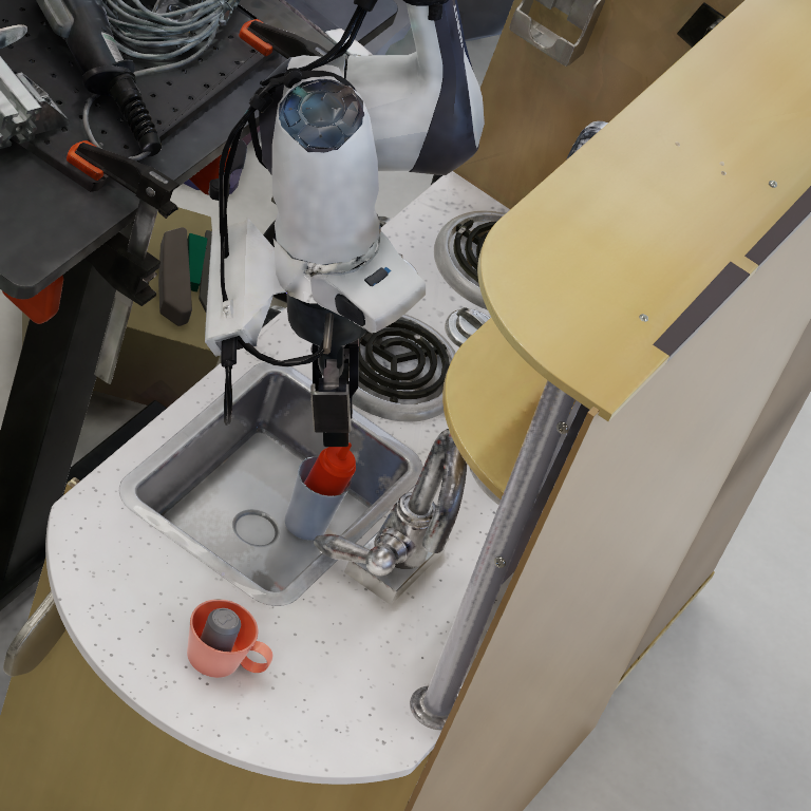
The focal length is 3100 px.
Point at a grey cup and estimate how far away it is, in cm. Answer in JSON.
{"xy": [317, 507], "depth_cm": 274.7}
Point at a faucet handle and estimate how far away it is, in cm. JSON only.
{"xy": [338, 546], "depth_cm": 264.8}
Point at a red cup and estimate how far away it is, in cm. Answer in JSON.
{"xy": [222, 666], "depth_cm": 254.2}
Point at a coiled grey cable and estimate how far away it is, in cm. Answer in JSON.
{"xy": [147, 41], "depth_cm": 281.4}
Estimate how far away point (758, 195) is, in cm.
250.9
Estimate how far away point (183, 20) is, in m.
2.878
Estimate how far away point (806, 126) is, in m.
2.592
